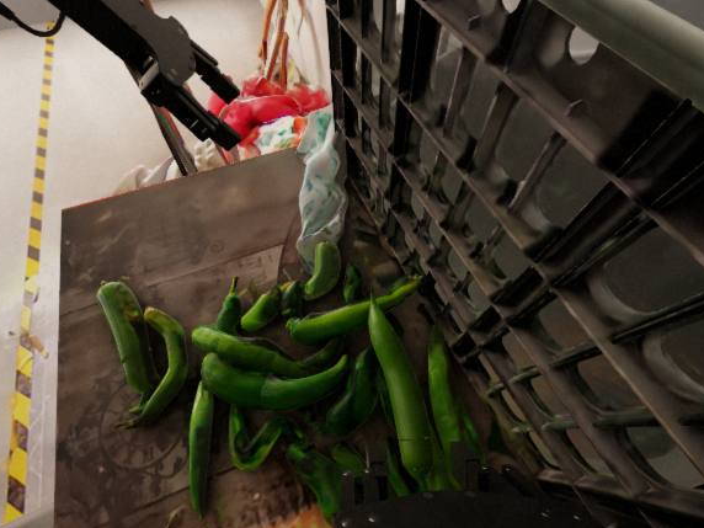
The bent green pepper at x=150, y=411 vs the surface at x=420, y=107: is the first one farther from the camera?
Yes
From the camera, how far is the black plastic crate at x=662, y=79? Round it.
By my estimate, the black plastic crate at x=662, y=79 is 8 centimetres from the camera.
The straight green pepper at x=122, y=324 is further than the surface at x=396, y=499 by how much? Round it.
The distance from the camera to the straight green pepper at x=122, y=324 exceeds that to the surface at x=396, y=499 by 16 centimetres.
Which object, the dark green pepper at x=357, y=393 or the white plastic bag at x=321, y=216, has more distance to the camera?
Of the dark green pepper at x=357, y=393 and the white plastic bag at x=321, y=216, the more distant from the viewpoint is the white plastic bag.
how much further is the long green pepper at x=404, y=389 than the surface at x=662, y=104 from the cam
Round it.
The depth of the long green pepper at x=404, y=389 exceeds that of the surface at x=662, y=104 by 16 centimetres.
